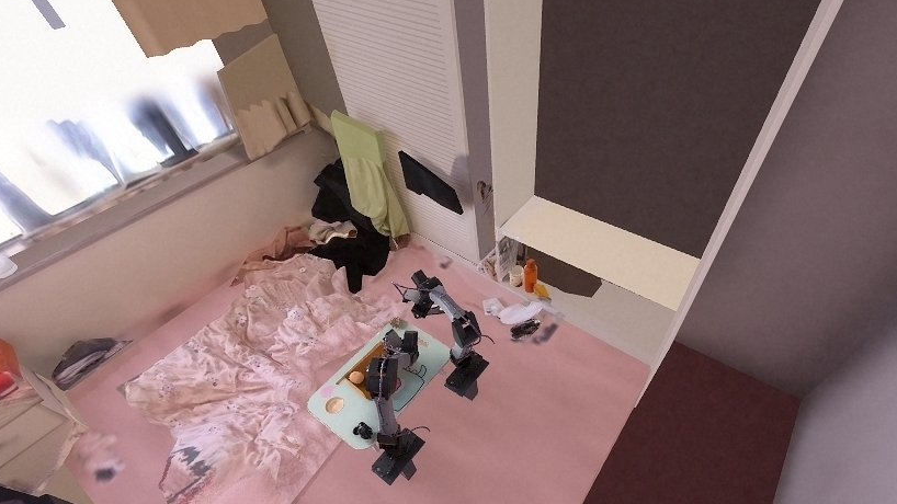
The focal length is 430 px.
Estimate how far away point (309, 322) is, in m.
2.29
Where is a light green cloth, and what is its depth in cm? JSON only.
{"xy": [375, 195], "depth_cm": 250.1}
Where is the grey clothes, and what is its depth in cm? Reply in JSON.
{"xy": [87, 356], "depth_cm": 216.2}
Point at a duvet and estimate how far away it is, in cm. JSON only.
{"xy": [238, 364], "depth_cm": 216.4}
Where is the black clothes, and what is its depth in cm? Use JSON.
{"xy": [335, 208], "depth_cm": 281.4}
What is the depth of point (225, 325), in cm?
227.8
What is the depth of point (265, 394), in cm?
211.6
